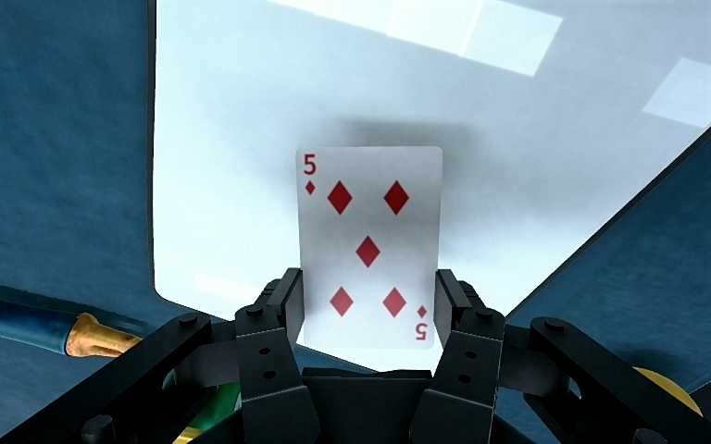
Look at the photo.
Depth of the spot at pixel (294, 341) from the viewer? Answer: 13.5 cm
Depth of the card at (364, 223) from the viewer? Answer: 14.4 cm
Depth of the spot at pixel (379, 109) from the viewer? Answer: 15.6 cm
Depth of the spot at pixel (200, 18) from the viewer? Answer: 14.4 cm
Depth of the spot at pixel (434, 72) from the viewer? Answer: 14.4 cm
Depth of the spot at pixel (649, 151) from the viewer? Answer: 15.0 cm
